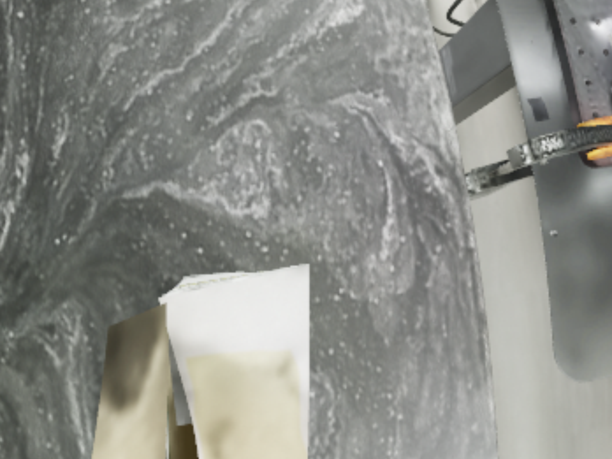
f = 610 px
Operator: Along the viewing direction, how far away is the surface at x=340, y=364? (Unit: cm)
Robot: 27.7cm
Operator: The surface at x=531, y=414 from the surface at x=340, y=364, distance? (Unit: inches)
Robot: 42.5in
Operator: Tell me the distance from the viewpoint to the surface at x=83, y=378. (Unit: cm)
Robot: 26.0cm
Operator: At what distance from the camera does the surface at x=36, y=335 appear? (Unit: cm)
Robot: 25.9cm
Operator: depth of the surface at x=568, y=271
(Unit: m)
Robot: 0.433m
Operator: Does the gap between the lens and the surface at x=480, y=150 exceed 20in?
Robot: yep
